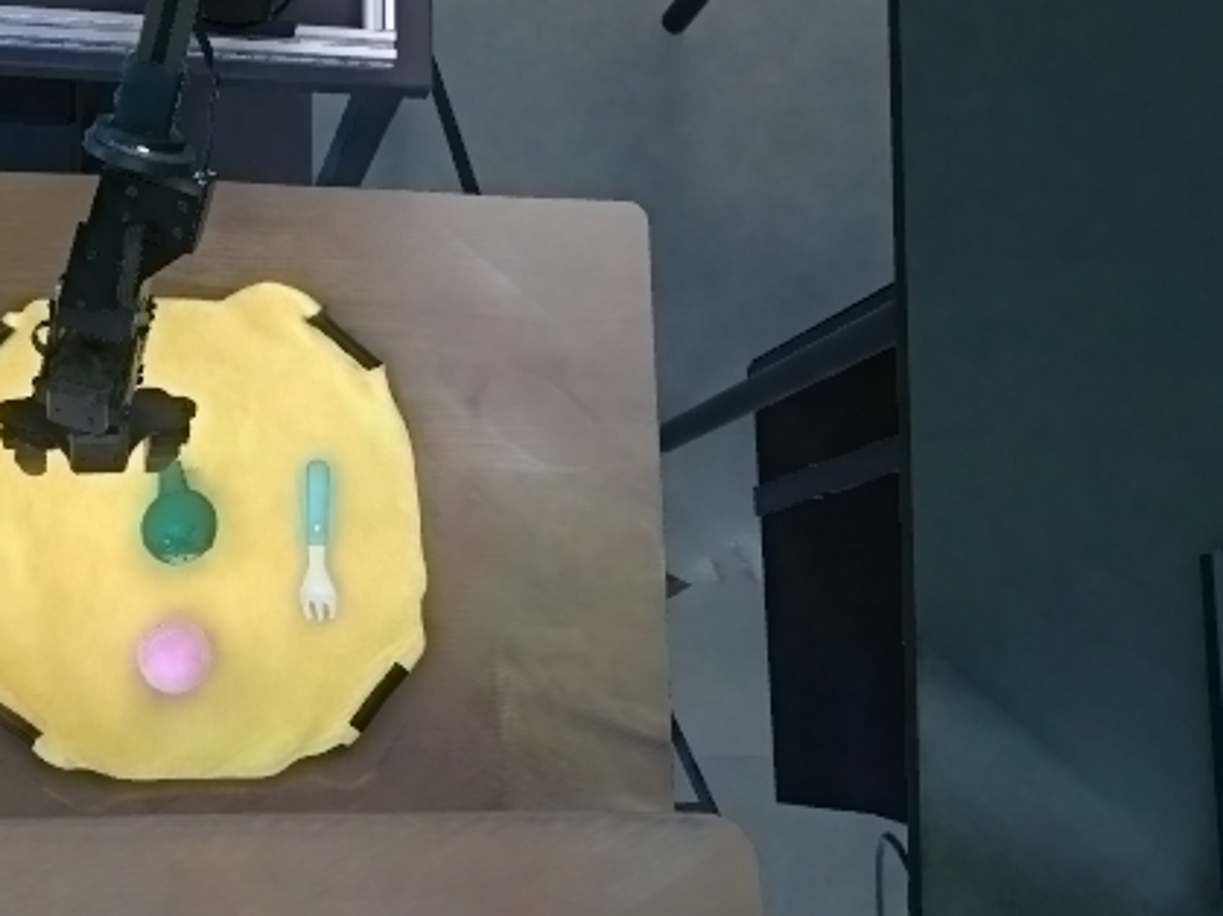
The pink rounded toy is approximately 1.7 inches in width.
